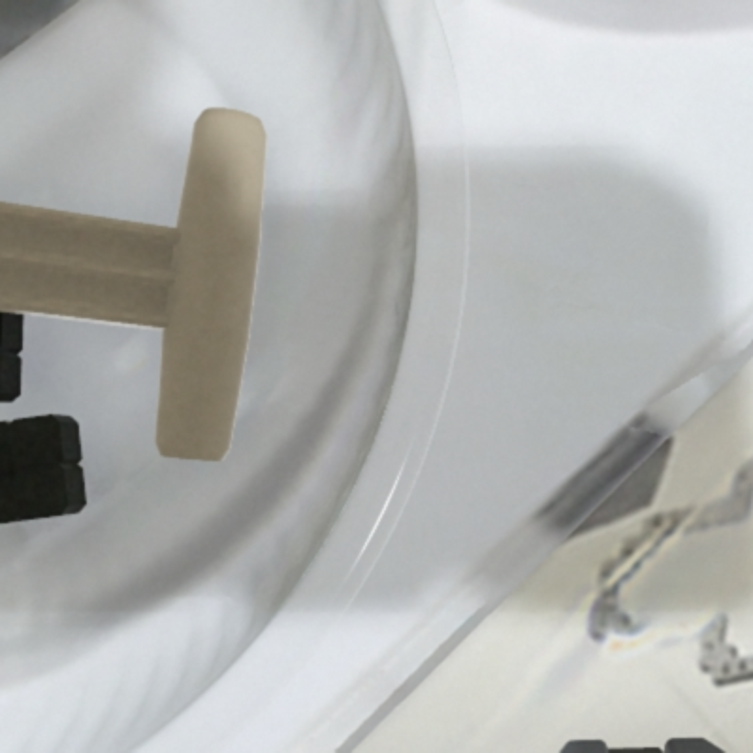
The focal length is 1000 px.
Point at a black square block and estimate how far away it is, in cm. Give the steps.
Position in the image: (34, 473)
Edge pixels: (15, 419), (29, 519)
Size in the image = √((29 − 15)² + (519 − 419)²) = 101 px
Real size ≈ 1.6 cm
Distance from the camera = focal length × real size ÷ size in the image = 1000 × 1.6 ÷ 101 = 15.8 cm
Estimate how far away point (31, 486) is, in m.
0.154
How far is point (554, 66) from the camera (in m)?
0.169
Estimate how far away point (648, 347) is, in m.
0.165
